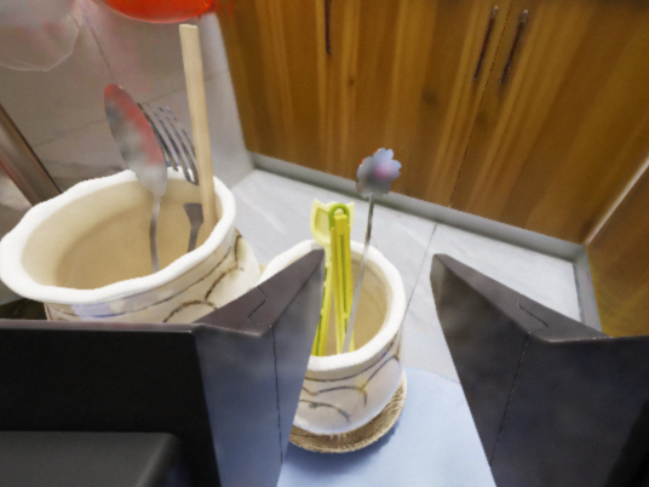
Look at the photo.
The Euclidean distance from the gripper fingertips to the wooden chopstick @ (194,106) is 10.8cm.
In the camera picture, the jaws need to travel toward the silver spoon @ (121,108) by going up.
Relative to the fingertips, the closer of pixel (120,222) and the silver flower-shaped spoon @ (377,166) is the silver flower-shaped spoon @ (377,166).
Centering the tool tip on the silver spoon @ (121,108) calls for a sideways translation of 11.6cm left.
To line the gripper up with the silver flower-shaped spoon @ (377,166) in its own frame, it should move 0.4cm right and 2.0cm up.
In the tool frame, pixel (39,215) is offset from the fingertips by 14.7cm left, 0.6cm up and 3.7cm forward.
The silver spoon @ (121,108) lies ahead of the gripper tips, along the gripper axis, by 6.2cm.
